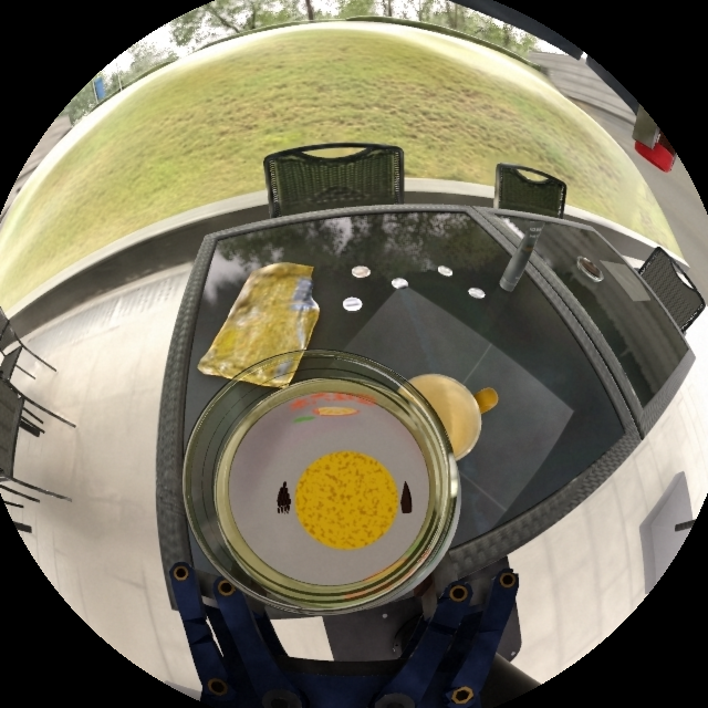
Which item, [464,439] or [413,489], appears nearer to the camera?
[413,489]

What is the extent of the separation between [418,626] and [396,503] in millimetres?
72

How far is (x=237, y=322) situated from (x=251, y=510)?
36.9cm

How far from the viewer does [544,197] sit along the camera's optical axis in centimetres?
84.5

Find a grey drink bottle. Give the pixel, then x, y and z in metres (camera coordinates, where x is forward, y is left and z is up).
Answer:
(288,428), at (0.085, 0.023, -0.026)

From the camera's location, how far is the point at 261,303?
1.350ft

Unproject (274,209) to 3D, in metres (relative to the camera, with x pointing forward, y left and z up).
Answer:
(0.763, 0.266, 0.486)

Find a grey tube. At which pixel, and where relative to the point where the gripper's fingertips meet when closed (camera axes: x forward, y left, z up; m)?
(522, 252), offset (0.262, -0.309, 0.249)

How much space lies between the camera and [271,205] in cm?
74.5

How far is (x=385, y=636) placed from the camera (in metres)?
0.354

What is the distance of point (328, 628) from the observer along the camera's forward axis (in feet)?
1.208

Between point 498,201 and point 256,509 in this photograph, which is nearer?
point 256,509

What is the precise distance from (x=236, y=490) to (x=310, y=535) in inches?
3.23

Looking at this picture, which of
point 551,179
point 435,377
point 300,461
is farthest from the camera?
point 551,179

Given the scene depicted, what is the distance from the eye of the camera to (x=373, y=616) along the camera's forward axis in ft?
1.280

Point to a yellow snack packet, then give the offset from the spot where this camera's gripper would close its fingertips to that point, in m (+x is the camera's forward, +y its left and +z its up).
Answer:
[264,333], offset (0.259, 0.130, 0.096)

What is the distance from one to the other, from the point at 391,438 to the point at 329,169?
924mm

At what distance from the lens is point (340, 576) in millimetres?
63

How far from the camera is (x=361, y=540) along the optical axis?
11.6cm

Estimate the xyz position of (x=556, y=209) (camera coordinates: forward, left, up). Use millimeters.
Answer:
(875, -998, 710)
